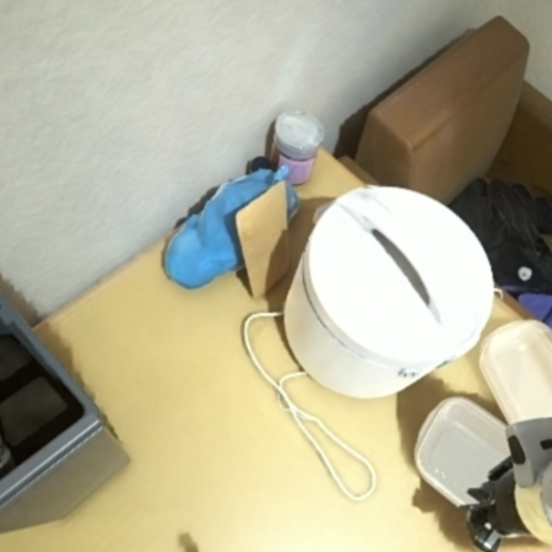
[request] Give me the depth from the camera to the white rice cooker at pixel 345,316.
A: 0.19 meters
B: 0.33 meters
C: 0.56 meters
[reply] C
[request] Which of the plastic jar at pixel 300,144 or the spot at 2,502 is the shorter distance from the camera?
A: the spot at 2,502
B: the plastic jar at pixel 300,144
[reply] A
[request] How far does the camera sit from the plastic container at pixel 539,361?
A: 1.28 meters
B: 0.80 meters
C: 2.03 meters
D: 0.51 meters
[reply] B
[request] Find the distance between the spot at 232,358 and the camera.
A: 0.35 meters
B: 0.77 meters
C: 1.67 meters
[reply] B
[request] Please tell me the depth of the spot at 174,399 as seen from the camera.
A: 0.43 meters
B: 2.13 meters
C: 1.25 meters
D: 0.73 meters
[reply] D
